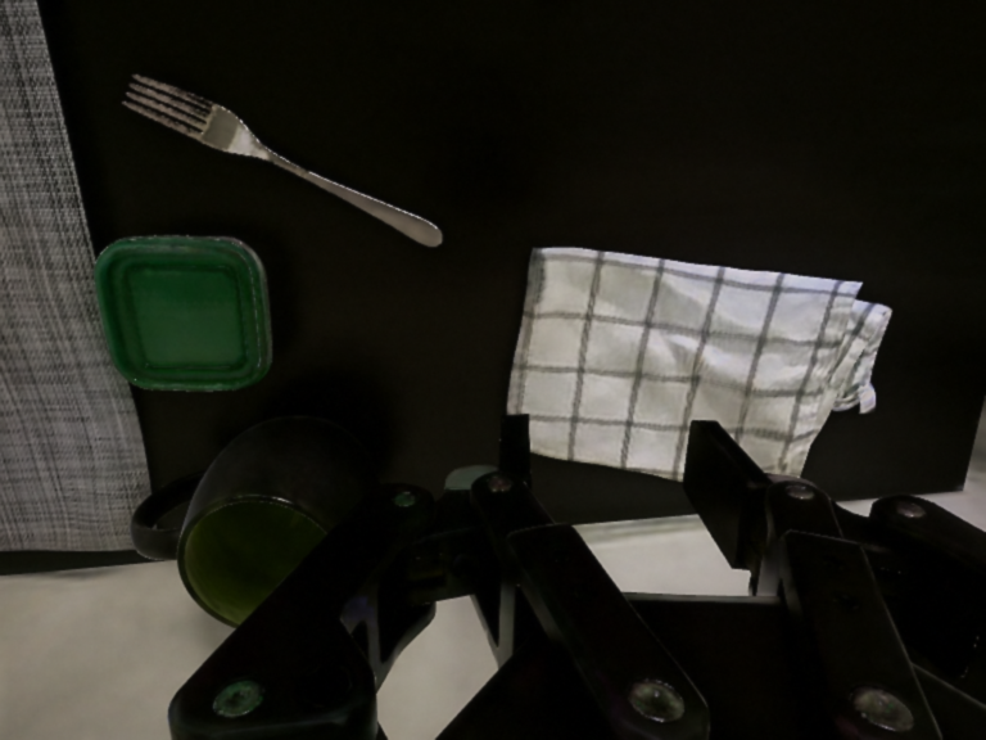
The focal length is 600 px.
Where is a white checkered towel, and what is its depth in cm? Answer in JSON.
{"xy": [596, 383], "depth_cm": 39.5}
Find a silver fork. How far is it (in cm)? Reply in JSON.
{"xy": [221, 125], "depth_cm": 33.4}
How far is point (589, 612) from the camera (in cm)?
8.0
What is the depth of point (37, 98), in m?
0.32
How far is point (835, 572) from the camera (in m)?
0.09
